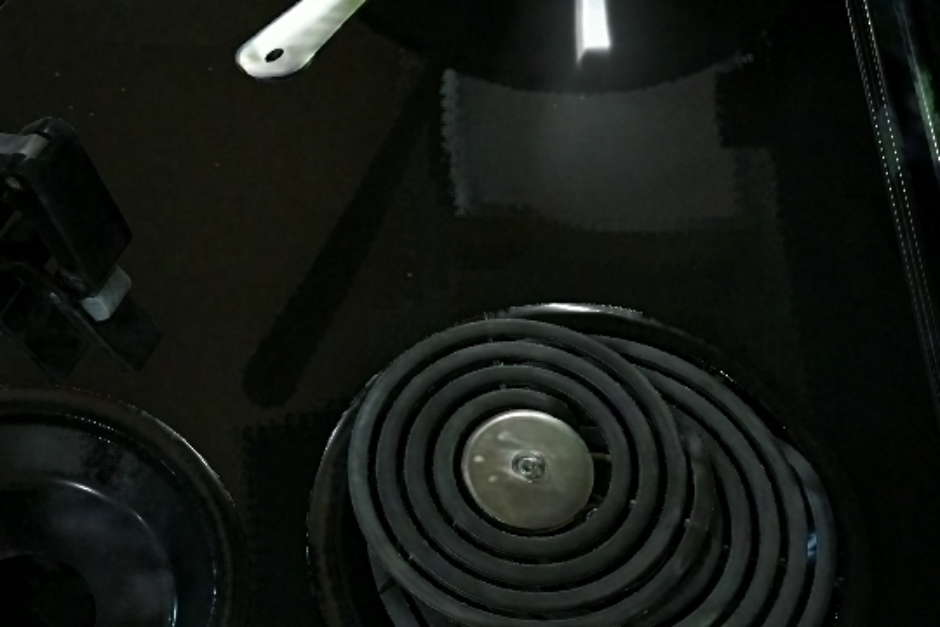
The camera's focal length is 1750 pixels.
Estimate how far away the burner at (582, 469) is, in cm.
71.3
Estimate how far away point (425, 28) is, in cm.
87.4
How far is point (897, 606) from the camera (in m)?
0.714
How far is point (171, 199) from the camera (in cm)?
79.5
